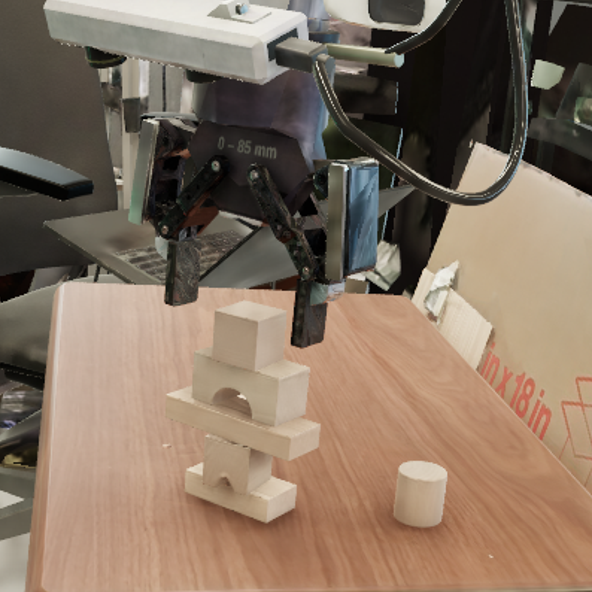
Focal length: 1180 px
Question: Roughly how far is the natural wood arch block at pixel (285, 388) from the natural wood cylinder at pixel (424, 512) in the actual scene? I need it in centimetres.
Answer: 11.1 cm.

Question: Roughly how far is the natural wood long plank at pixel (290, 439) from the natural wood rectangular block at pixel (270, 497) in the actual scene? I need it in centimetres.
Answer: 4.7 cm.

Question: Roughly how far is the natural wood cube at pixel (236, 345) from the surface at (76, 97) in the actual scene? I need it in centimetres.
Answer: 150.1 cm.

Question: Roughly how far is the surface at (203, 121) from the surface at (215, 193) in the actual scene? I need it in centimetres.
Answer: 3.9 cm.

